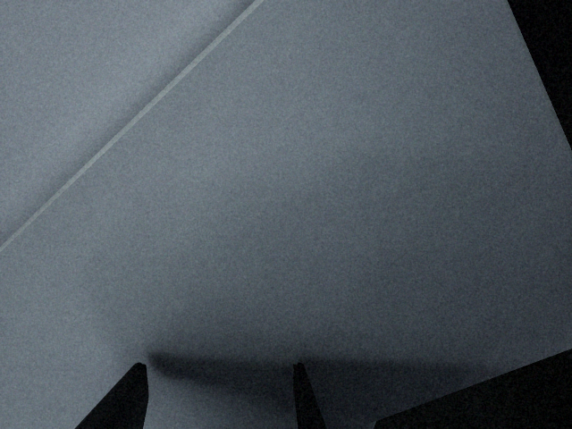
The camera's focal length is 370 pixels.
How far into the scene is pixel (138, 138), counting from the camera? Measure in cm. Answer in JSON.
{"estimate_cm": 7.1}
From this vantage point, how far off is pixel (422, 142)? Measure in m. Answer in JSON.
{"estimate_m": 0.070}
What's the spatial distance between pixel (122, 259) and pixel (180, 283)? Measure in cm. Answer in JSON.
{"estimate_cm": 1.5}
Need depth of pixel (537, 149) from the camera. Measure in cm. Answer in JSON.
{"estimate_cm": 7.0}
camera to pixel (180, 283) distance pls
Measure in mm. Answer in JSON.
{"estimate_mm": 91}
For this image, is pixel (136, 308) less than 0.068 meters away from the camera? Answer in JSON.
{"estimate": false}
